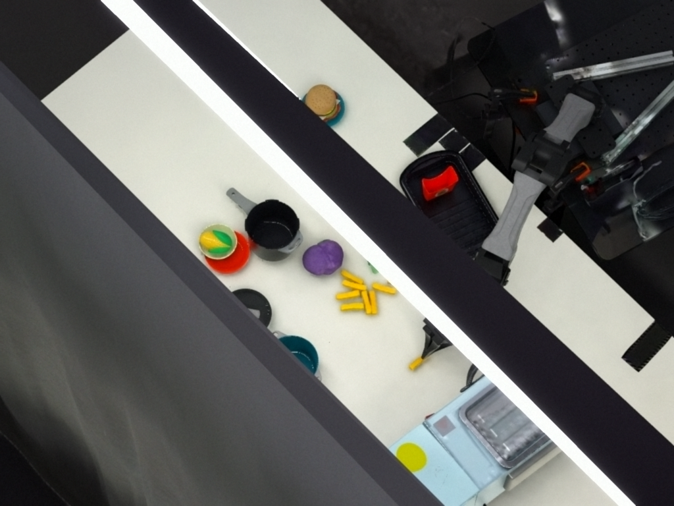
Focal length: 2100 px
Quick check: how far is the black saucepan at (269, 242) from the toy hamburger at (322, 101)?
That's roughly 0.33 m.
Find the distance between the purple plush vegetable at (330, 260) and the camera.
Depth: 4.45 m.
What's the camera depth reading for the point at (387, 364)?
Close to 4.43 m.
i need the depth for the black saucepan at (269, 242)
That's 4.52 m.
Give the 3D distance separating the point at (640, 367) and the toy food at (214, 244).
Just about 0.94 m.
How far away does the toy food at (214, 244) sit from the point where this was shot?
Approximately 4.46 m.
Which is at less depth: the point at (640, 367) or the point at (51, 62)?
Going with the point at (640, 367).
